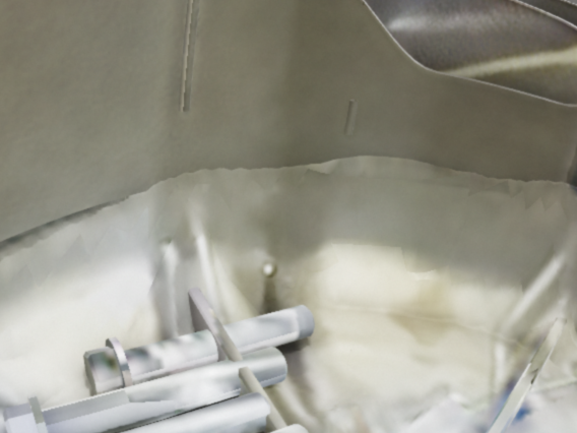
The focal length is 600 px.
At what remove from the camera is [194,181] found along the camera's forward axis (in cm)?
8.8

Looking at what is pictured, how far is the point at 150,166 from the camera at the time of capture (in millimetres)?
83

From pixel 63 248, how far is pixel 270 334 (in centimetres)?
3.2

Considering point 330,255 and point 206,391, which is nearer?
point 206,391

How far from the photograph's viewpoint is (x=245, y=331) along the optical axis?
0.084 meters

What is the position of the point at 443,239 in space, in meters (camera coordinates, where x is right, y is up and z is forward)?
(0.026, -0.004, 0.099)

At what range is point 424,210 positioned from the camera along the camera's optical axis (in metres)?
0.098

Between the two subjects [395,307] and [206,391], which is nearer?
[206,391]

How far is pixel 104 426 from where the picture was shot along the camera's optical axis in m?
0.067

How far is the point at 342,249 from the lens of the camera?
0.325 feet

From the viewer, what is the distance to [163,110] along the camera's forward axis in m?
0.080

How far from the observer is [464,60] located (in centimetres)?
10.6

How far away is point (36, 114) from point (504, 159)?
0.235 feet

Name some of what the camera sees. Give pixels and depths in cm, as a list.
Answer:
- loose bolt [219,423]: 6.9 cm

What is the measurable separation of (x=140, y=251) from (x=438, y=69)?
0.218 feet

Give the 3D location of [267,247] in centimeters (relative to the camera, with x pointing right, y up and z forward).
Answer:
(-0.3, -0.5, 9.7)

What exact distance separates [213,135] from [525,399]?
0.203 ft
